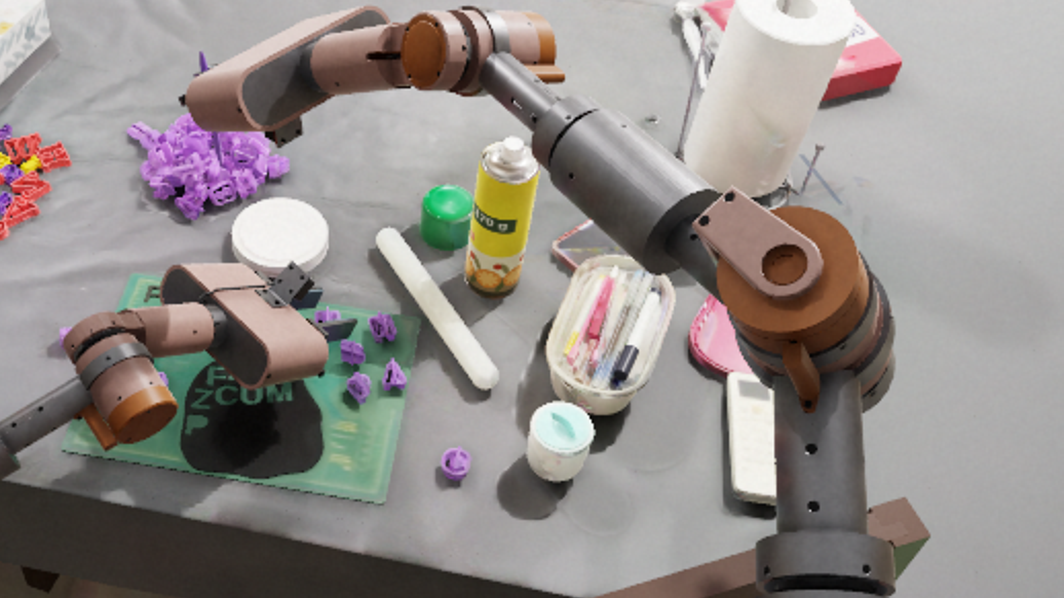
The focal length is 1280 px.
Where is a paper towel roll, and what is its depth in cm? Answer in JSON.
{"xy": [765, 95], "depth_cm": 131.0}
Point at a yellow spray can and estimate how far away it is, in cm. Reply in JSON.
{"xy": [502, 249], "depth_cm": 126.1}
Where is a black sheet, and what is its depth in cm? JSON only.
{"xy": [286, 426], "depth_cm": 119.8}
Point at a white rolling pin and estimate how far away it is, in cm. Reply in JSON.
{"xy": [395, 253], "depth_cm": 132.1}
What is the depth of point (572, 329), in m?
1.246
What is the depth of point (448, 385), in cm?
124.5
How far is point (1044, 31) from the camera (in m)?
1.672
